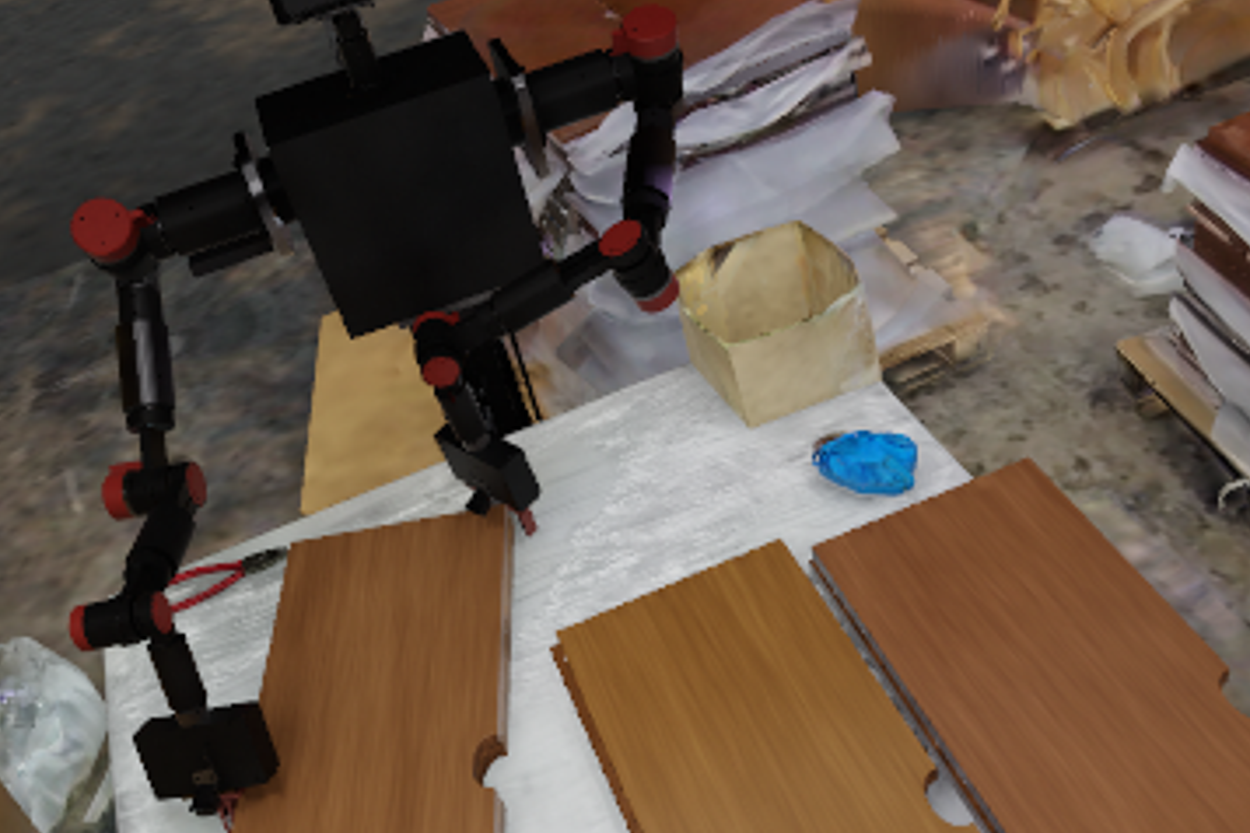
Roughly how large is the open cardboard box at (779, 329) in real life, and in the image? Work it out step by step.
Real size ≈ 28.9 cm
Endpoints: (744, 234), (808, 408)
Size in the image = √((808 − 744)² + (408 − 234)²) = 185 px
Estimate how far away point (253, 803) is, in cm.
148.6
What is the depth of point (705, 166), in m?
2.515
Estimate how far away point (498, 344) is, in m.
2.118
